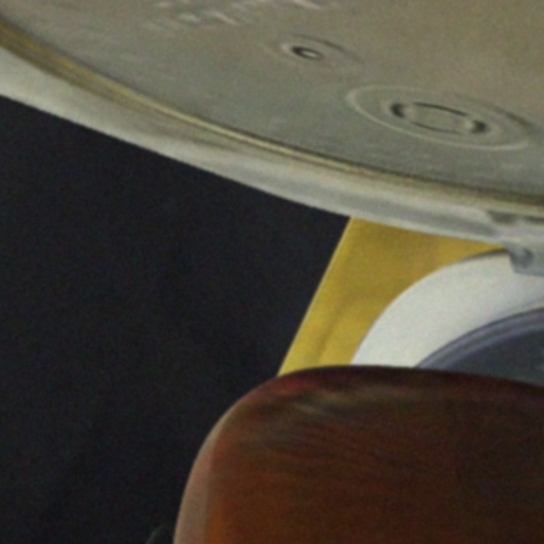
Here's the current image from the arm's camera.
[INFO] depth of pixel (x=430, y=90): 19 cm.
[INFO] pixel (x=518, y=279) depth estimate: 32 cm.
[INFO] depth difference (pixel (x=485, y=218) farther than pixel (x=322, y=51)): 11 cm.
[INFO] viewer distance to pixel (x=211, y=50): 21 cm.
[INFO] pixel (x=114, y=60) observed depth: 24 cm.
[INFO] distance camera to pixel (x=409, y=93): 20 cm.
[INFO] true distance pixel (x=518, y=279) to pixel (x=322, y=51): 16 cm.
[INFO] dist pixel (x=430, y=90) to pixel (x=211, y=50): 5 cm.
